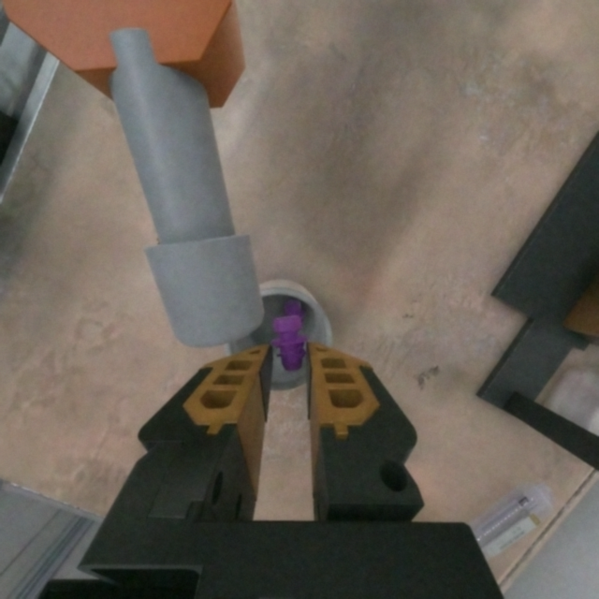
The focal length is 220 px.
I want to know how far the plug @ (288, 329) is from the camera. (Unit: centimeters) around 11.6 centimeters
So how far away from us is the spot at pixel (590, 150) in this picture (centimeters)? around 21.0 centimeters
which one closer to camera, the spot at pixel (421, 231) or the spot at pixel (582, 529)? the spot at pixel (421, 231)
